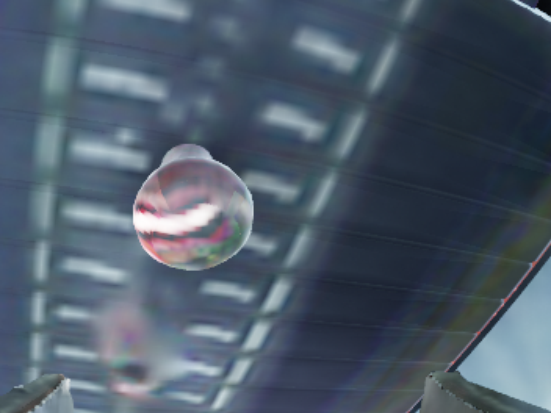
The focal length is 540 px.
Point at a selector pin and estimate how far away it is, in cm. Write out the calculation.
Location: (210, 224)
Opposite edges: (156, 259), (229, 169)
Span in the image = sqrt((229 - 156)**2 + (259 - 169)**2) = 116 px
Real span ~ 2.7 cm
Depth = focal length * real span / span in the image = 540 * 2.7 / 116 = 12.6 cm
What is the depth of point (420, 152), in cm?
15.1
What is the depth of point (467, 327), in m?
0.217
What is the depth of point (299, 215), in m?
0.162
